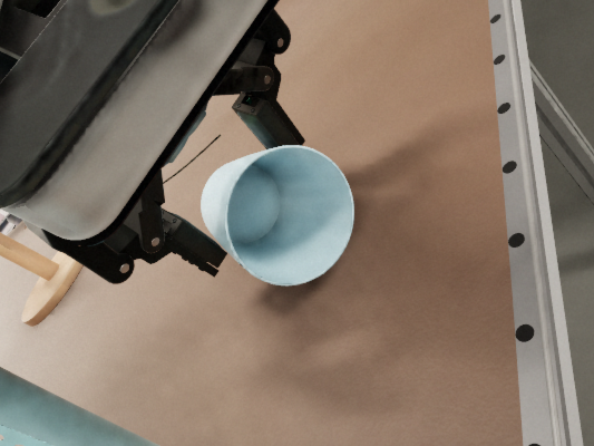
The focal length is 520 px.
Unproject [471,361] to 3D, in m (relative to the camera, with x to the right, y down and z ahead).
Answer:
(0.062, 0.049, 0.185)

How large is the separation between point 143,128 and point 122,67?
0.017 meters

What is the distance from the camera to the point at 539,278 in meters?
0.183

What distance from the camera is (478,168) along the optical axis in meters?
0.237

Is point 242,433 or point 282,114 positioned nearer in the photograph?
point 242,433

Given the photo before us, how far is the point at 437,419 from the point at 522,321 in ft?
0.147

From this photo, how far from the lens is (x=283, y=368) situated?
25.9 cm

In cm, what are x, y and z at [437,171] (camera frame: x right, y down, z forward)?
(6.9, -2.5, 25.8)

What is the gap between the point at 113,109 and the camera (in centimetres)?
12.0

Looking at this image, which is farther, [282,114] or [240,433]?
[282,114]

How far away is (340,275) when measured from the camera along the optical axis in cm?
26.7

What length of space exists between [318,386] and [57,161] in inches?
6.26

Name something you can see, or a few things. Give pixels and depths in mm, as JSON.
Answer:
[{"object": "blue cup", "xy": [276, 209], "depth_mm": 344}, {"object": "wooden cup rack", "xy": [58, 273], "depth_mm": 687}]

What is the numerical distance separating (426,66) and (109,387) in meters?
0.323

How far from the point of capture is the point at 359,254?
0.266m

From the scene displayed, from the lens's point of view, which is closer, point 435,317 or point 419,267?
point 435,317

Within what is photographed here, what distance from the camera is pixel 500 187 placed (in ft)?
0.725

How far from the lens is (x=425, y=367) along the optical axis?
0.198 meters
